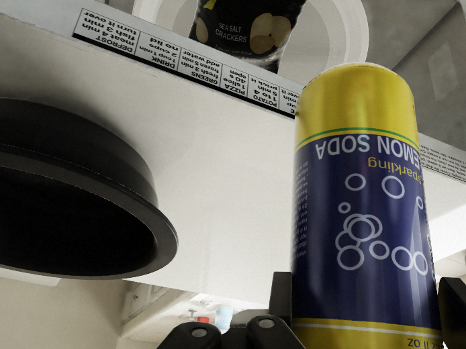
Is the black bowl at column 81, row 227 leftward or rightward of the gripper?
1) right
2) left
=> 2
Would a 9.1in advance of the TCP along its approach vector fall short of the black bowl?
1) Yes
2) No
=> 2
